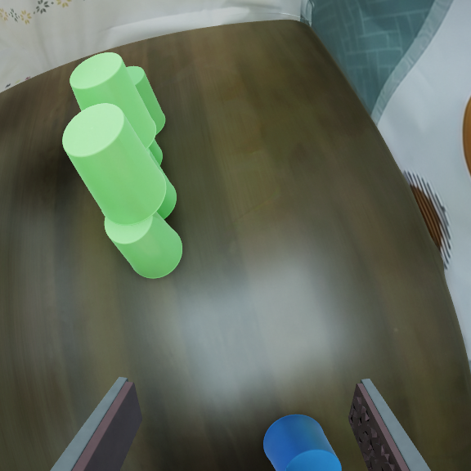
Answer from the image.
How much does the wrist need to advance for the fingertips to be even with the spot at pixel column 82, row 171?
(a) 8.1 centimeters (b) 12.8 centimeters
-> (a) 8.1 centimeters
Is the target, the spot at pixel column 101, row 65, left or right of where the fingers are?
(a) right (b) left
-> (b) left
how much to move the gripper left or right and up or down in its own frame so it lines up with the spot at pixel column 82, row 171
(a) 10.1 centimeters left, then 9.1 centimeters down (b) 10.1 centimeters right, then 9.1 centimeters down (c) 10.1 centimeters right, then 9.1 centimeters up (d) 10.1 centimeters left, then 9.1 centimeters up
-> (d) 10.1 centimeters left, then 9.1 centimeters up
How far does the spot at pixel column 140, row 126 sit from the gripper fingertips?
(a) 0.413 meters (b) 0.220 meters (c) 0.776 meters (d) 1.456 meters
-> (b) 0.220 meters
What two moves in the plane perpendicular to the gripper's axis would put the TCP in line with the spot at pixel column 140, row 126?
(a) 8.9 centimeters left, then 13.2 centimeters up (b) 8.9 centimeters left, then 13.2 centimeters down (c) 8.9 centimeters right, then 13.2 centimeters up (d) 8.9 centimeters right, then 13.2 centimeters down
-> (a) 8.9 centimeters left, then 13.2 centimeters up
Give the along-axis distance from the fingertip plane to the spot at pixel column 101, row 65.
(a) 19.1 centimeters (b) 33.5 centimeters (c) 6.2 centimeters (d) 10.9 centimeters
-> (d) 10.9 centimeters
